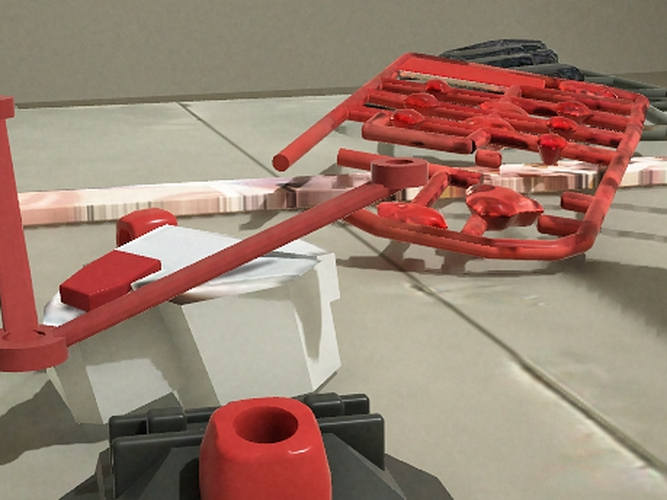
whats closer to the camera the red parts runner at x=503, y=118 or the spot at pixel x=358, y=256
spot at pixel x=358, y=256

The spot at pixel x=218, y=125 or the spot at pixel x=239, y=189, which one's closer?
spot at pixel x=239, y=189

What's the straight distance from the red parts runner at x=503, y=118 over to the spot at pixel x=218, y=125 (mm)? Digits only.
109

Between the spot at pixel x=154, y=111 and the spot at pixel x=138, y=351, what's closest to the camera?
spot at pixel x=138, y=351

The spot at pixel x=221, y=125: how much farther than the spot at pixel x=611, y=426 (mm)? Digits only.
200

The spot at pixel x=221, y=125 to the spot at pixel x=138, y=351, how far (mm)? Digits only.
207

